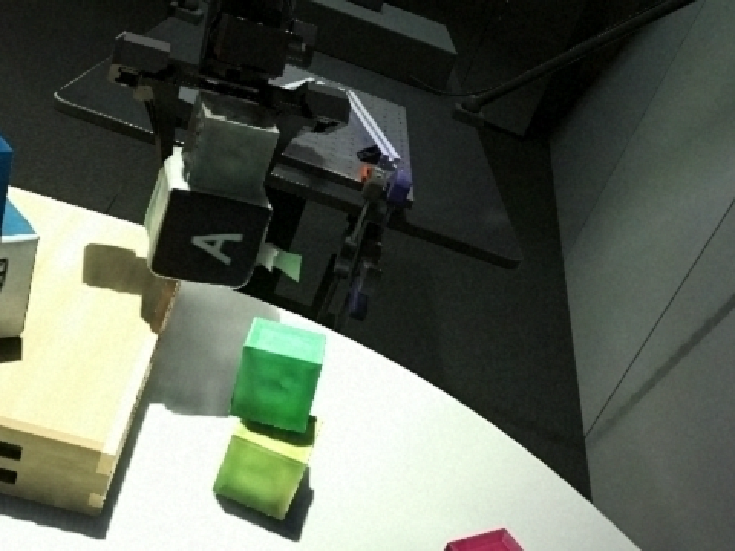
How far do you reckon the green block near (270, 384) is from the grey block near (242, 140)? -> ~6.9 inches
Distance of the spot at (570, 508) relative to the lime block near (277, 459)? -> ~11.1 inches
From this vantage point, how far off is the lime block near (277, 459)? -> ~21.1 inches
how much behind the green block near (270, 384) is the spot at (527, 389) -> ~71.5 inches
